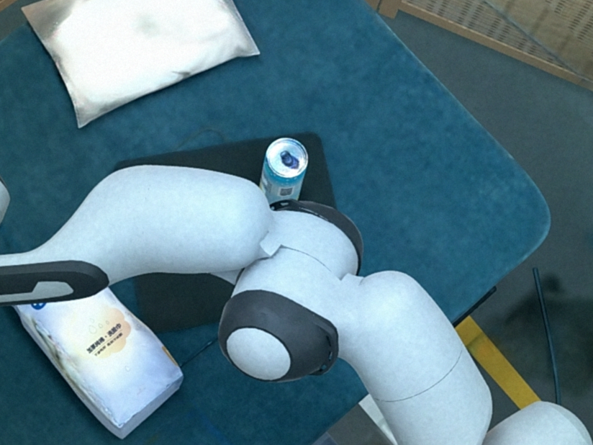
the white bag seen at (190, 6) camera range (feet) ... 6.7
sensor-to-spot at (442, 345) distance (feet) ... 4.8
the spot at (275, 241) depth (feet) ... 4.8
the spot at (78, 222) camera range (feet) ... 4.9
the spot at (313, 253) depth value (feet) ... 4.8
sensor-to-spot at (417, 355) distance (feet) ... 4.8
